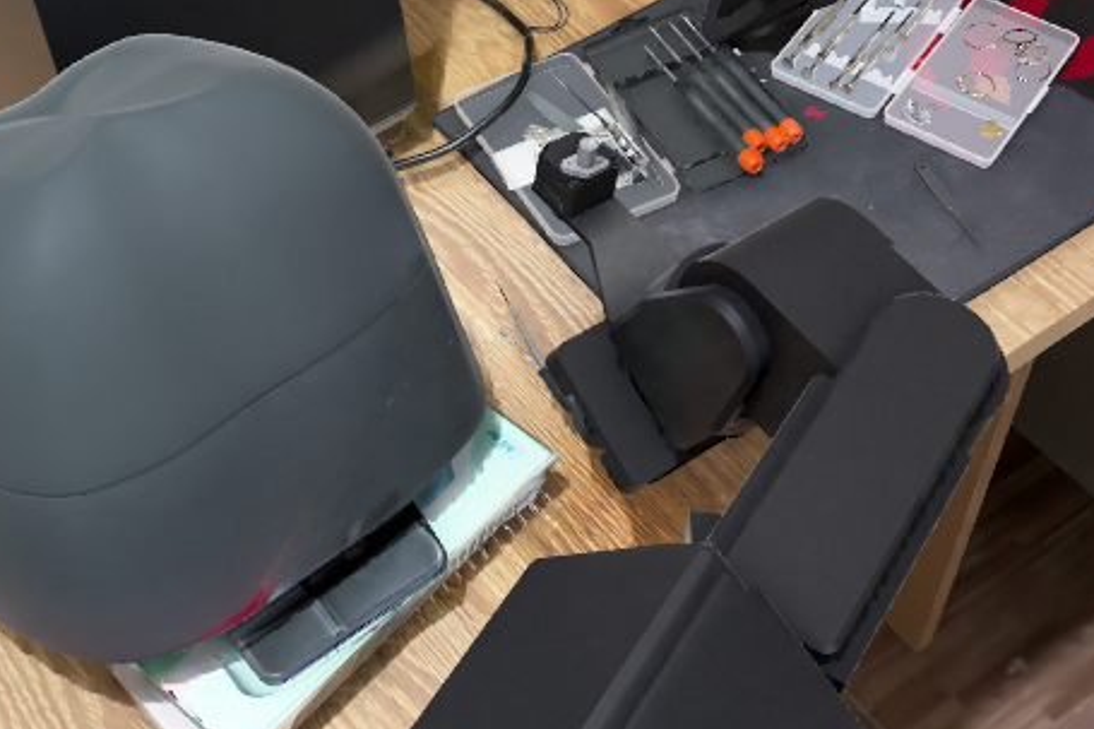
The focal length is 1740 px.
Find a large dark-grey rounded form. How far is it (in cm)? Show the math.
Location: (246, 323)
Edge pixels: (19, 103), (282, 594)
Size in pixels = sqrt((282 - 19)^2 + (594 - 103)^2) = 557 px
Physical size ≈ 22.2 cm
Distance = focal length * physical size / size in pixels = 1740 * 22.2 / 557 = 69.4 cm
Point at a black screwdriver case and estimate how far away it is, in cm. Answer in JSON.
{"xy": [664, 128], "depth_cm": 95.2}
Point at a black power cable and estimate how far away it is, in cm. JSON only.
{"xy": [446, 147], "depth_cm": 93.3}
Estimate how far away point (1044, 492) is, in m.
1.710
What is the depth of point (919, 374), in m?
0.570
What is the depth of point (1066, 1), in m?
0.996
